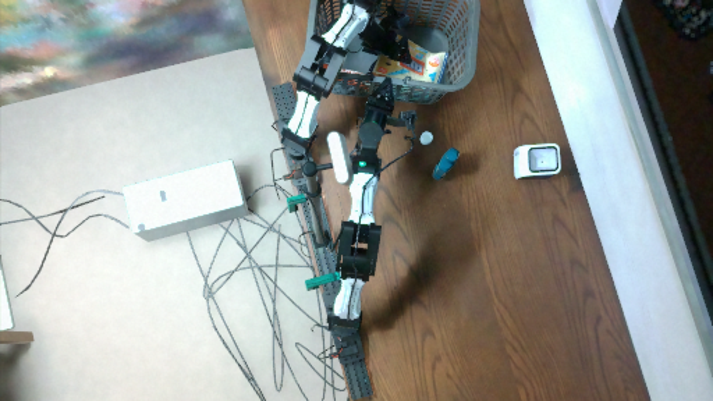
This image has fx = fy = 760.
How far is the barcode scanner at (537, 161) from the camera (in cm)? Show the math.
Actual size ≈ 12.5 cm
Edges: (514, 161), (559, 161)
Size in pixels = 559 - 514 = 45 px
Distance from the camera = focal length × actual size / size in pixels = 760 × 12.5 / 45 = 211.1 cm
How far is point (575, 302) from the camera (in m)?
2.134
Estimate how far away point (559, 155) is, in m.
2.112
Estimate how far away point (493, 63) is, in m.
2.247
